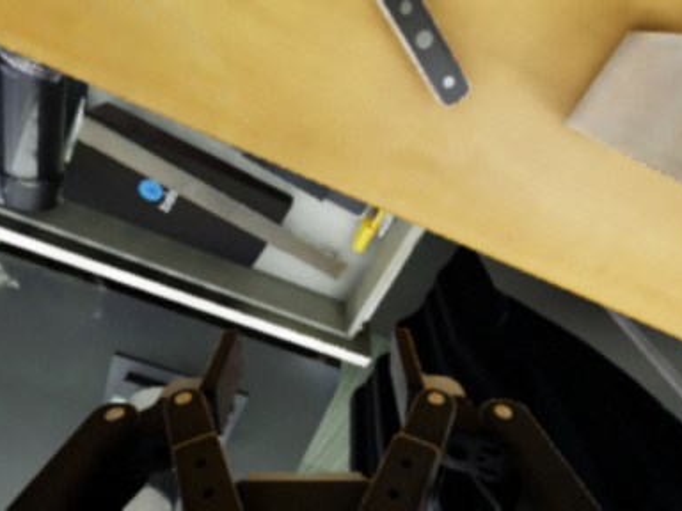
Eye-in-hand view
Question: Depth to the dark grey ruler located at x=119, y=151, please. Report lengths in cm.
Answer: 38.4 cm, roughly.

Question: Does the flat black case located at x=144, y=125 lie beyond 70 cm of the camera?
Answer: nope

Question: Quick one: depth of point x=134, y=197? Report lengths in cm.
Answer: Close to 41.2 cm.

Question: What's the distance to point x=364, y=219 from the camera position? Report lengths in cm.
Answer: The camera is 45.1 cm from point x=364, y=219.

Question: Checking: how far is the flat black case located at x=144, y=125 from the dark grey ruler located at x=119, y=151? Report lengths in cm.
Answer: It's about 3.7 cm.

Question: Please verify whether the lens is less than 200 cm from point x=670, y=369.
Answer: yep

